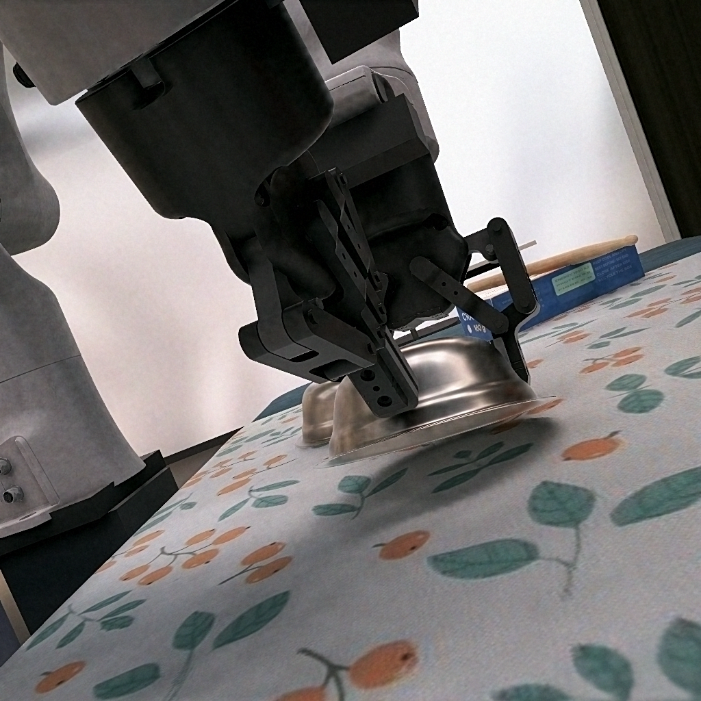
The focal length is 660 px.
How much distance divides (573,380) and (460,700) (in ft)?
0.964

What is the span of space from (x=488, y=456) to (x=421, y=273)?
11.8 cm

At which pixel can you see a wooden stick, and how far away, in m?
[589,250], 0.708 m

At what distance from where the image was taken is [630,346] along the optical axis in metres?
0.458

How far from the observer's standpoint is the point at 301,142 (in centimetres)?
20.9

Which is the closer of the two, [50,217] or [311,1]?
[311,1]

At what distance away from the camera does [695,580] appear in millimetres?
178

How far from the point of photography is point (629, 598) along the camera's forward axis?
18.2 centimetres

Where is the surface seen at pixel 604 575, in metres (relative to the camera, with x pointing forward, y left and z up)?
(0.198, -0.076, -0.067)

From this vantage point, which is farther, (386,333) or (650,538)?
(386,333)

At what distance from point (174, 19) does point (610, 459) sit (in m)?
0.232

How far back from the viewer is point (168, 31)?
6.97 inches

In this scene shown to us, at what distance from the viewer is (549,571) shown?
0.212 meters

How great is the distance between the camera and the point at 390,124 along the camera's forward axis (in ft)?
1.129

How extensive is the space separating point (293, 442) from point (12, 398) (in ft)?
0.949

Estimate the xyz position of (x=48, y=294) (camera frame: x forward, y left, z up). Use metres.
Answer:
(0.700, 0.318, 0.059)

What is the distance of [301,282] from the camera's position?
9.06 inches

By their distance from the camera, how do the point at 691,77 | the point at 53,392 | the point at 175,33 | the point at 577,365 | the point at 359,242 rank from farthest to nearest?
1. the point at 691,77
2. the point at 53,392
3. the point at 577,365
4. the point at 359,242
5. the point at 175,33
